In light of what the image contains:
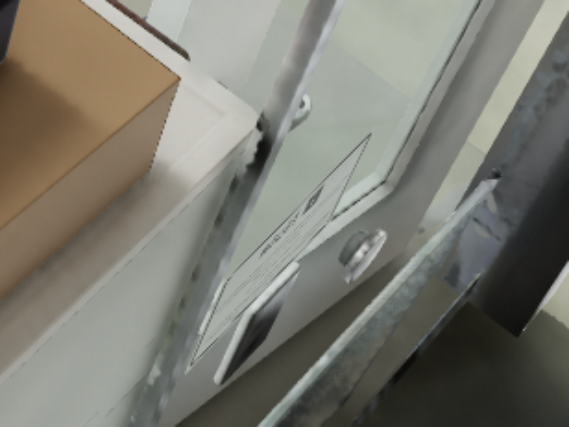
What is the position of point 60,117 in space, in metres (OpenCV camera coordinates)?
(-0.136, -0.058, 1.290)

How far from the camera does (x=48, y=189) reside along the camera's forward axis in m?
1.257

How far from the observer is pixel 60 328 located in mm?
1338

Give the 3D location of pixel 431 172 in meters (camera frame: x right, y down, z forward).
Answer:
(0.219, -0.061, 3.199)

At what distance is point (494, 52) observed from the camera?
2967 millimetres

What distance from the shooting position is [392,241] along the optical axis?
131.20 inches

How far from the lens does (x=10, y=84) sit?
129.5 cm

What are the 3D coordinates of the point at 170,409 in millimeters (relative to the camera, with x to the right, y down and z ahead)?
(-162, 279, 3042)

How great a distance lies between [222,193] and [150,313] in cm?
11.0

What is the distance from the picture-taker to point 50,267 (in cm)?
134.4

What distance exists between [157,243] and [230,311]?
0.265 meters

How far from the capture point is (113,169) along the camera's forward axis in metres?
1.339

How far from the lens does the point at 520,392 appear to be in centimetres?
336.5

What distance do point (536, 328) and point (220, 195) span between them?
79.53 inches

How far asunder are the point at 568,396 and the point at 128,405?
180.5 cm

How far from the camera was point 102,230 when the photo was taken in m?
1.372
